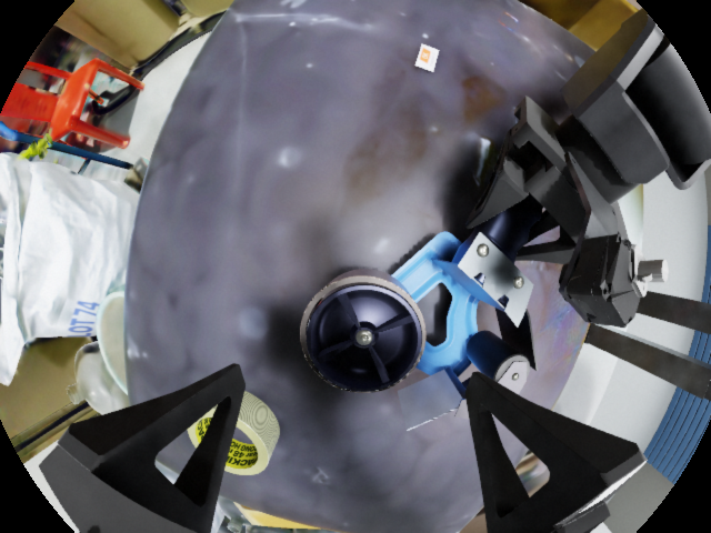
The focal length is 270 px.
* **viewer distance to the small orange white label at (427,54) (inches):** 9
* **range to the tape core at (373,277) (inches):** 7
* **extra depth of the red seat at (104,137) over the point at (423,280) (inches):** 24
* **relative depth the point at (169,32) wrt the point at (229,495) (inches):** 19
